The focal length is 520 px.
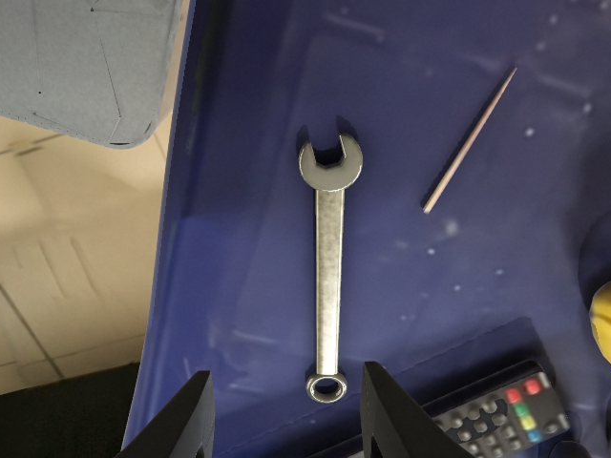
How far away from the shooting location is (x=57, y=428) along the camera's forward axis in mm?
938

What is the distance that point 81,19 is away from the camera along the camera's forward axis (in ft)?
1.786

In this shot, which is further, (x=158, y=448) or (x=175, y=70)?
(x=175, y=70)

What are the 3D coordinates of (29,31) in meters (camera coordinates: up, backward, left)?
(0.210, -0.548, 0.293)

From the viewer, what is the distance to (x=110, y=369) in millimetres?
1048

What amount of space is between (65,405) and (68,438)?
0.094m

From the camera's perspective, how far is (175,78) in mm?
630

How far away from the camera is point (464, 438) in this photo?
0.744ft

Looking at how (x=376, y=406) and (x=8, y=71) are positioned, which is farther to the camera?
(x=8, y=71)

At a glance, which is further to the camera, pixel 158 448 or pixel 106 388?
pixel 106 388

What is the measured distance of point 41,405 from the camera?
101.1 centimetres

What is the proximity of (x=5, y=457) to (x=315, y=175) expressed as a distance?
0.998 m

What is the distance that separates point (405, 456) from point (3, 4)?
62.6 cm

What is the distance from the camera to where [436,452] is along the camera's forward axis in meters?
0.072

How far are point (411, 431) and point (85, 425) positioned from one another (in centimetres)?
99.5

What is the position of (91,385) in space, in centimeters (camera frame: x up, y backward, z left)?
(-30.8, -102.2, 42.3)

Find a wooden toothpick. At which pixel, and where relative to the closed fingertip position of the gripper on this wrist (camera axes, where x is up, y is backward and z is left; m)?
(463,151), offset (0.062, -0.069, -0.059)

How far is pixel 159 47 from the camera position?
559 mm

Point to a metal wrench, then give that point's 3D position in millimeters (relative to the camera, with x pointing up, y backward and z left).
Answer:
[331, 184], at (16, -184, -9)
